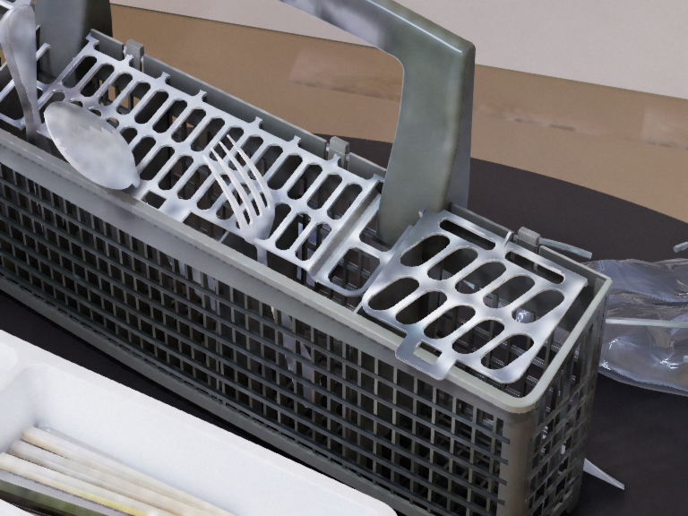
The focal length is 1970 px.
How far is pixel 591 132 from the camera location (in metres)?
2.471

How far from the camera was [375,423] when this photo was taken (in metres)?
0.963

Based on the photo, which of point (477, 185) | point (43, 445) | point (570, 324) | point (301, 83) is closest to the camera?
point (570, 324)

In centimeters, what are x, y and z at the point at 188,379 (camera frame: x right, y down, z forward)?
(-8.2, 6.4, 103.4)

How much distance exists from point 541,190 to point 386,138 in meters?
1.236

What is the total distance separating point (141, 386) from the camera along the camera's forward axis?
106.6 cm

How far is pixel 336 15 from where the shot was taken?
0.935m

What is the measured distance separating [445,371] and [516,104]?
1635mm

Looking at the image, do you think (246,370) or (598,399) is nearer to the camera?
(246,370)

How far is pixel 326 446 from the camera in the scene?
1015 mm

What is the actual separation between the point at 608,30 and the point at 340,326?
1.778 m

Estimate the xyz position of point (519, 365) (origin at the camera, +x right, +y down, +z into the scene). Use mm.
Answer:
(80, 49, 896)

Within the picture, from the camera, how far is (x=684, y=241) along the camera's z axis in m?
1.180

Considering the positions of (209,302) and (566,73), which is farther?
(566,73)

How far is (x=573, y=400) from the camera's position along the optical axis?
3.109 ft

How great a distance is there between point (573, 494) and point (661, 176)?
1450 millimetres

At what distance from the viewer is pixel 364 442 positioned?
0.985m
